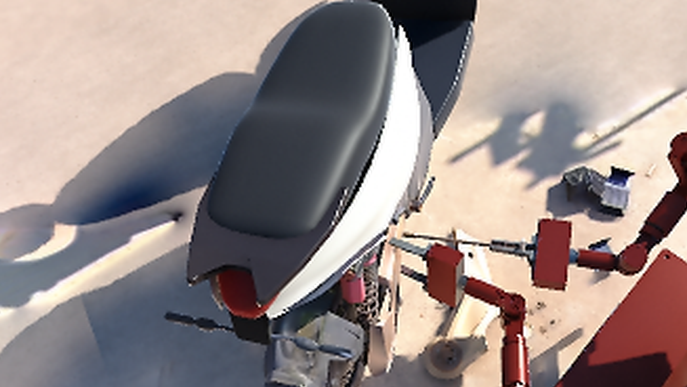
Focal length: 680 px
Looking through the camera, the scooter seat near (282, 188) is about 1.21 m away.
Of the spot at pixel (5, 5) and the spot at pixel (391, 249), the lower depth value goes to the spot at pixel (391, 249).
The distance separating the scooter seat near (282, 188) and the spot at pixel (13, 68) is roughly 1.59 m.
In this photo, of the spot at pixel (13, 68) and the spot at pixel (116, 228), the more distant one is the spot at pixel (13, 68).
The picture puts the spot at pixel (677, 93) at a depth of 2.11 m.
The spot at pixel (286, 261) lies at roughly 1.13 m from the camera.
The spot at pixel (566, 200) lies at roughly 1.98 m from the camera.
